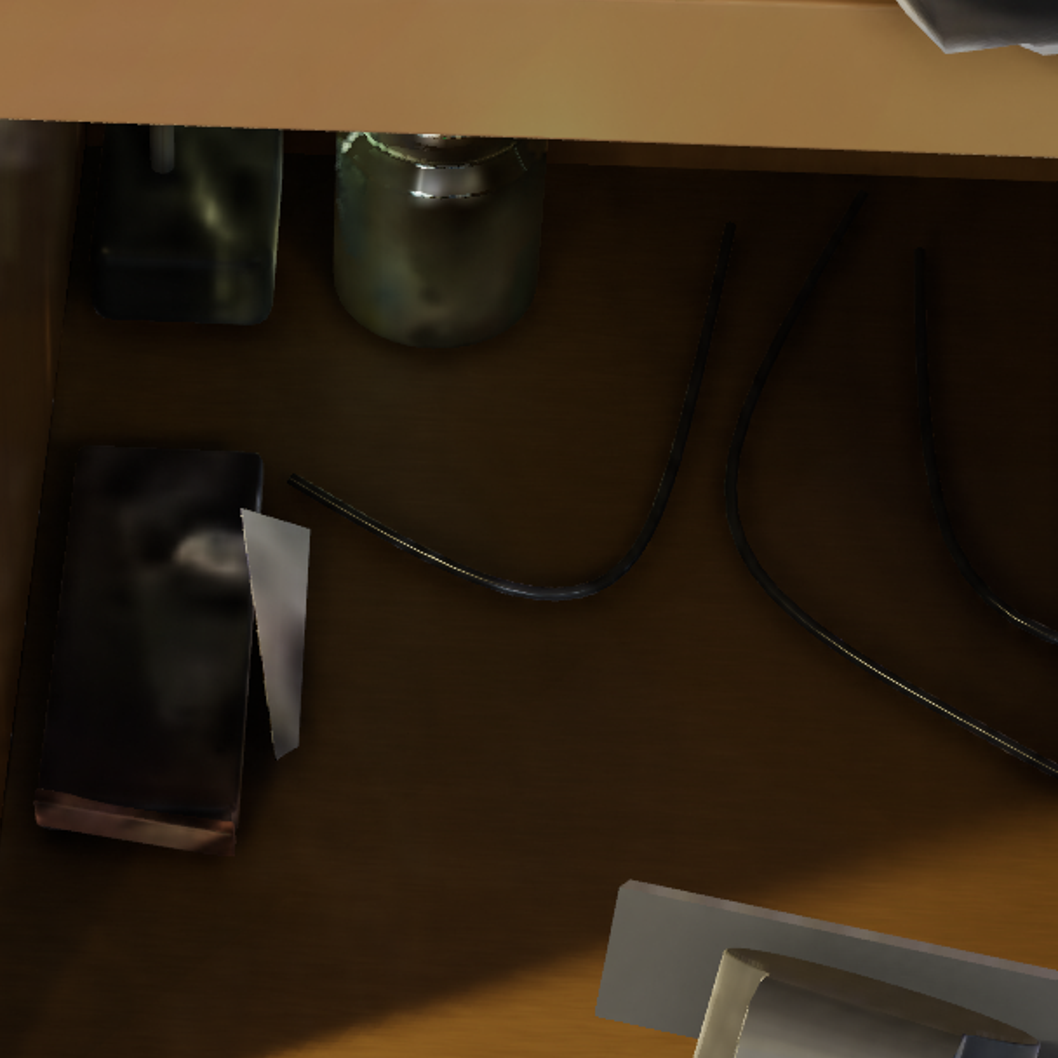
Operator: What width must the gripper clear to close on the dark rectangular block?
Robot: ~5.2 cm
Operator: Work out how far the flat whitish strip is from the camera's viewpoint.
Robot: ~113.0 cm
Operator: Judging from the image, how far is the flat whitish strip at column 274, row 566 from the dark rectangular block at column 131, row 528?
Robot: ~4.0 cm
